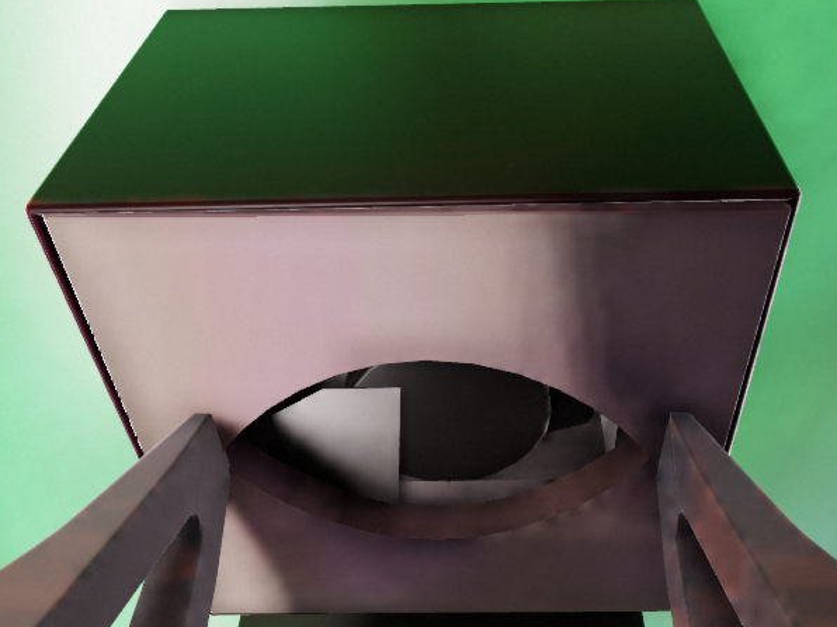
does the gripper need to shift right to line up with the black box seen at (528, 107) -> yes
Along the approach axis, how far is the black box seen at (528, 107) ahead of the jaws in inches? Leave out the unit. -> 0.9
